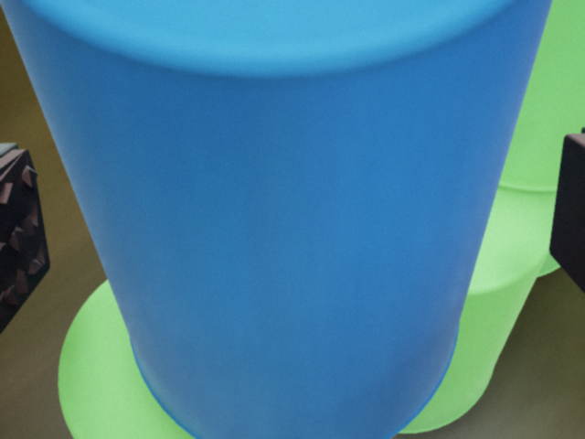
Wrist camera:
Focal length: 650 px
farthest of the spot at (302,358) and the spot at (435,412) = the spot at (435,412)
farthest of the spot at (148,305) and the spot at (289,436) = the spot at (289,436)
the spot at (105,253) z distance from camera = 7 cm
